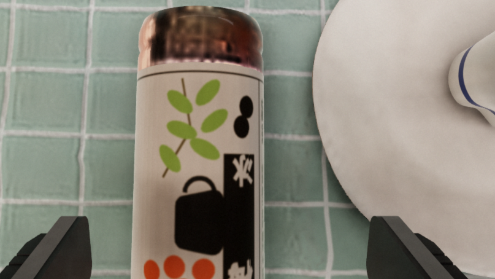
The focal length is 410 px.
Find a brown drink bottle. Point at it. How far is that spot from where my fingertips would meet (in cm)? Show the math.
Where the fingertips would meet: at (228, 233), depth ≈ 13.0 cm
Brown drink bottle: at (213, 118), depth ≈ 17.2 cm
Ahead = object depth − fingertip depth = 17.2 − 13.0 = 4.2 cm
Right of the fingertips ≈ -0.6 cm
Down from the fingertips ≈ -3.6 cm
Straight-line distance = √(ahead² + right² + down²) = √(4.2² + (-0.6)² + (-3.6)²) = 5.6 cm
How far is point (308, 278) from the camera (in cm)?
22.8
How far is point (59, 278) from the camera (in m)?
0.10
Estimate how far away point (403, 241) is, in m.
0.10
